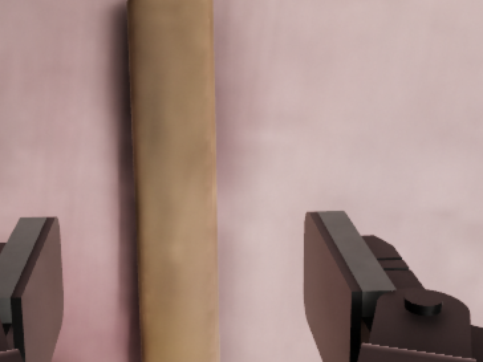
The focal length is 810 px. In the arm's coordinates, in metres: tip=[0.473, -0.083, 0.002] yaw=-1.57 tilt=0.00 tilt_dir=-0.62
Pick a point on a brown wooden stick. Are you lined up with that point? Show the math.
Brown wooden stick: pixel (186, 108)
Going straight down, the gripper lands at: (180, 231)
Offset right in the image ≈ 0.002 m
Offset up in the image ≈ 0.026 m
Image right, in the arm's axes = (cos(yaw), sin(yaw)) = (cos(-1.57), sin(-1.57)) = (0.001, -1.000)
Image up, in the arm's axes = (-sin(yaw), cos(yaw)) = (1.000, 0.001)
Move = offset right × image right + offset up × image up = 0.002 × (0.001, -1.000) + 0.026 × (1.000, 0.001) = (0.026, -0.002) m
New position = tip + move = (0.473, -0.083) + (0.026, -0.002) = (0.499, -0.085) m
Length of the move = √(0.026² + (-0.002)²) = 0.026 m
Lined up (within 0.02 m)? 0.026 ≥ 0.02, so no
